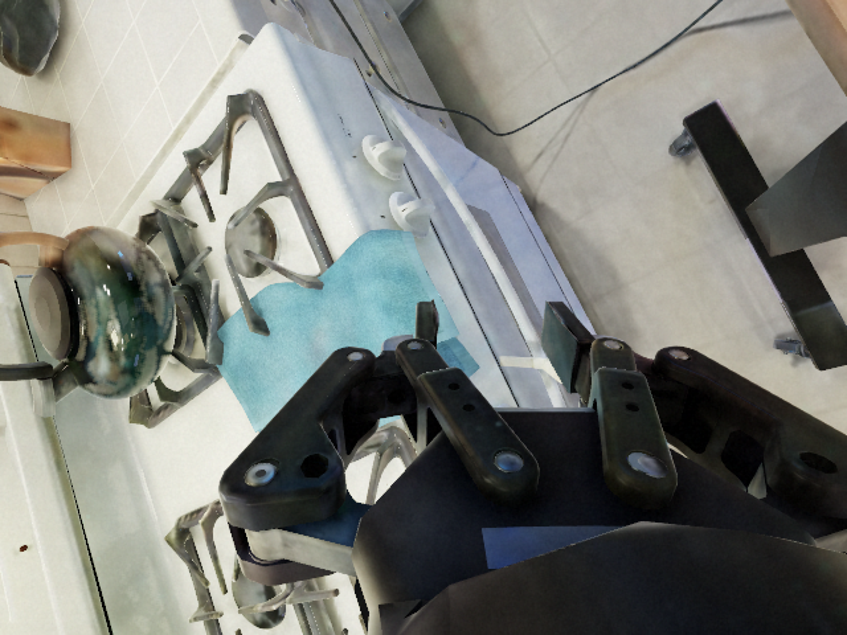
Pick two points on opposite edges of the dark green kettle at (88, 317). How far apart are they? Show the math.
Physical size ≈ 20.0 cm
Edge pixels: (88, 226), (88, 392)
Apparent size = 392 − 226 = 166 px
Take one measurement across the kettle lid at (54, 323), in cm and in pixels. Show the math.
Physical size ≈ 11.3 cm
Edge pixels: (40, 267), (63, 359)
Apparent size = √((63 − 40)² + (359 − 267)²) = 95 px
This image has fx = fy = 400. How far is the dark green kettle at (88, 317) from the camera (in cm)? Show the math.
Distance = focal length × physical size / apparent size = 400 × 20.0 / 166 = 48.2 cm
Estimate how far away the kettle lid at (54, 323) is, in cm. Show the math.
Distance = focal length × physical size / apparent size = 400 × 11.3 / 95 = 47.6 cm
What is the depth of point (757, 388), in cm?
10.5
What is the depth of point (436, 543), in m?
0.067
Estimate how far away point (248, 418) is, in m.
0.498
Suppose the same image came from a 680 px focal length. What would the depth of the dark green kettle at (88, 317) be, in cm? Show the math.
Distance = focal length × physical size / apparent size = 680 × 20.0 / 166 = 81.9 cm
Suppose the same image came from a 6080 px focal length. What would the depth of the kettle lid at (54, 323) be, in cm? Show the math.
Distance = focal length × physical size / apparent size = 6080 × 11.3 / 95 = 723.2 cm
